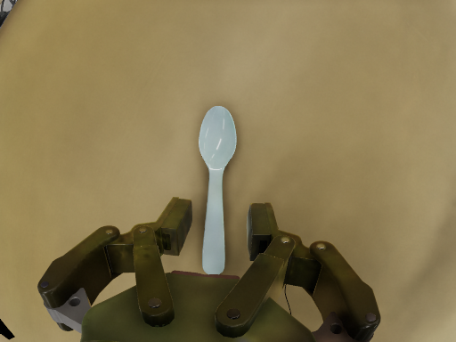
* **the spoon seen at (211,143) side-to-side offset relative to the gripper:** Left 1cm.
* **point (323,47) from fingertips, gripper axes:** Right 10cm, up 15cm, forward 7cm.
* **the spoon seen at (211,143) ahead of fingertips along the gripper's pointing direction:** 4cm.
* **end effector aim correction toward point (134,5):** Left 11cm, up 21cm.
